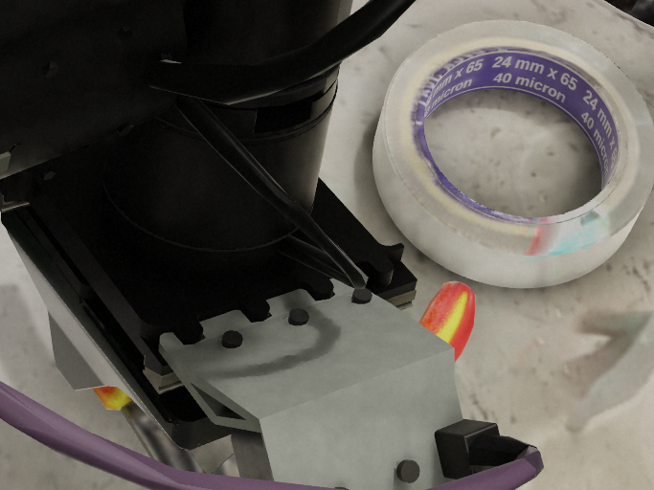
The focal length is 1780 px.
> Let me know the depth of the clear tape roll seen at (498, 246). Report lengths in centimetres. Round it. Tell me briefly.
Looks like 62 centimeters.
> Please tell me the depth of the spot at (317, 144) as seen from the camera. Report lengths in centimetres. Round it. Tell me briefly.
Maybe 45 centimeters.
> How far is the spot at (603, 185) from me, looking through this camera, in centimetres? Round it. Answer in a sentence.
That's 66 centimeters.
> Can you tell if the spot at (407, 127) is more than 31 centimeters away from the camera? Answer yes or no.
yes
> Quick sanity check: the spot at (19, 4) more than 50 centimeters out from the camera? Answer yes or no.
no
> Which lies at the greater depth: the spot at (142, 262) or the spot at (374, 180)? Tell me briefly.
the spot at (374, 180)
